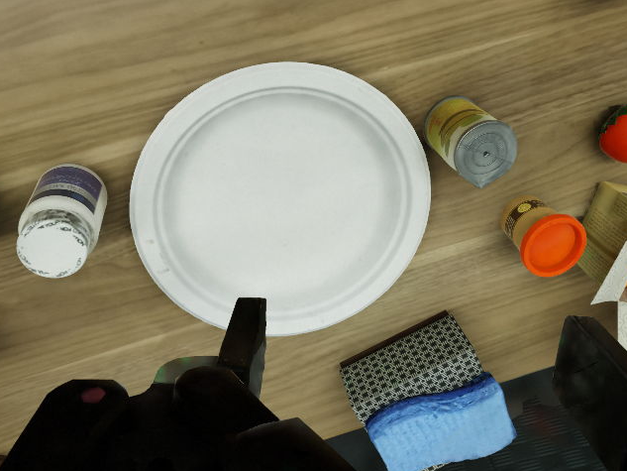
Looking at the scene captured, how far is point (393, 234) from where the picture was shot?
49.3 cm

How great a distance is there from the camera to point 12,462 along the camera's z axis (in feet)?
0.297

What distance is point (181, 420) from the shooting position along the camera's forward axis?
111 mm

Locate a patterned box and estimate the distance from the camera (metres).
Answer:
(448, 366), 0.506 metres

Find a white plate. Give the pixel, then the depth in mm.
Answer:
[322,174], 473 mm

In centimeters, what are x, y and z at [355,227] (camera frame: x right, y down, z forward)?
(3.3, -0.6, 49.9)

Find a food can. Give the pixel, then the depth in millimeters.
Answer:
(472, 133), 410 millimeters

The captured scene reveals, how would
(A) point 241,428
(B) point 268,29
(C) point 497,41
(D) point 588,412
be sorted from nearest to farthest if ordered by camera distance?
1. (A) point 241,428
2. (D) point 588,412
3. (B) point 268,29
4. (C) point 497,41

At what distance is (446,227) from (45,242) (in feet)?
0.987

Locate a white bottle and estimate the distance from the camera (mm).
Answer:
[53,193], 390 mm

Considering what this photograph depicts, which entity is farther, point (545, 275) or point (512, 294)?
point (512, 294)

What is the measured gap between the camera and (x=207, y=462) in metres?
0.113

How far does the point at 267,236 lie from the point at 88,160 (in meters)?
0.139

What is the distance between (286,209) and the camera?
1.578ft

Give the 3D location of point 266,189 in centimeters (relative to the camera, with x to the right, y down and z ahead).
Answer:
(-3.4, -3.4, 47.1)

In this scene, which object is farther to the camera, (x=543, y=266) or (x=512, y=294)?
(x=512, y=294)

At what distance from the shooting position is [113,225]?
0.465m

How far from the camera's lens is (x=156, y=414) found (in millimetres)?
112

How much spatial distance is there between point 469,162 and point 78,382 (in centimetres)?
34.8

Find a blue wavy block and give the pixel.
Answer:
(433, 438)

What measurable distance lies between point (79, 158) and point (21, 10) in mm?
98

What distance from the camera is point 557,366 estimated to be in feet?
0.519
